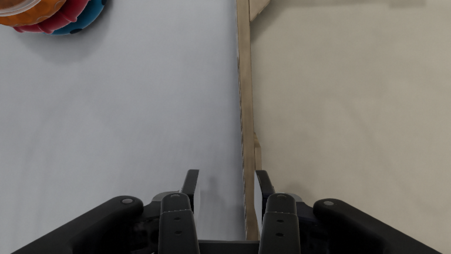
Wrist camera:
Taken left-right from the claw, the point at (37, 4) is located 0.124 metres left.
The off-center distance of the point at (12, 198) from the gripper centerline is 0.213 metres left.
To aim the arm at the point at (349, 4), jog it 0.105 metres right and 0.122 metres up.
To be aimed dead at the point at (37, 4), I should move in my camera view up.
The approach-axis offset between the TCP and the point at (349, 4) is 0.118 metres.
